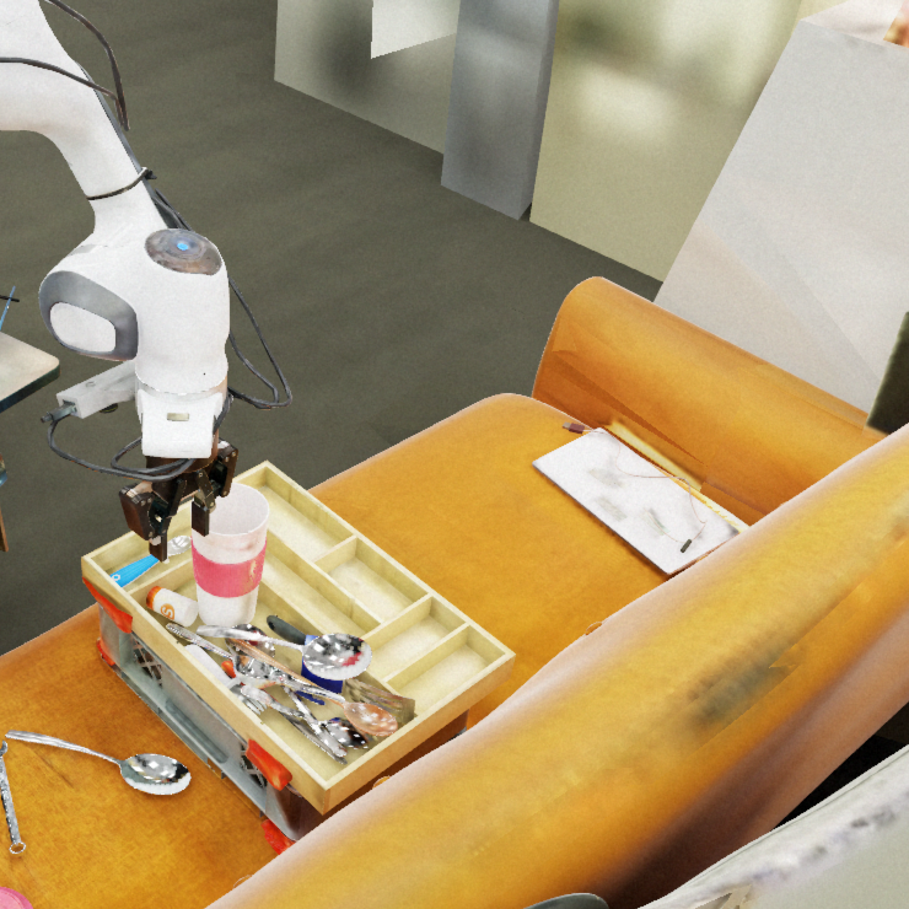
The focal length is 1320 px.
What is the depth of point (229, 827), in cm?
150.1
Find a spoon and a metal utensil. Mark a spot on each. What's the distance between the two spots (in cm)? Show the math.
Spoon: pixel (252, 672), depth ≈ 151.0 cm
Metal utensil: pixel (324, 656), depth ≈ 148.5 cm
Difference in the image plane ≈ 8.5 cm
Depth difference = 151.0 - 148.5 = 2.5 cm
Straight-line distance = √(difference in the image plane² + depth difference²) = √(8.5² + 2.5²) = 8.9 cm
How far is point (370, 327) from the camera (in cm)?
321.0
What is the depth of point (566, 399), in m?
2.220
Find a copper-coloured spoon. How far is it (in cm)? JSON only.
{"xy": [367, 721], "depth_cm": 145.5}
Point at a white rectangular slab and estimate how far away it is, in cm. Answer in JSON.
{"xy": [625, 484], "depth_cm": 198.8}
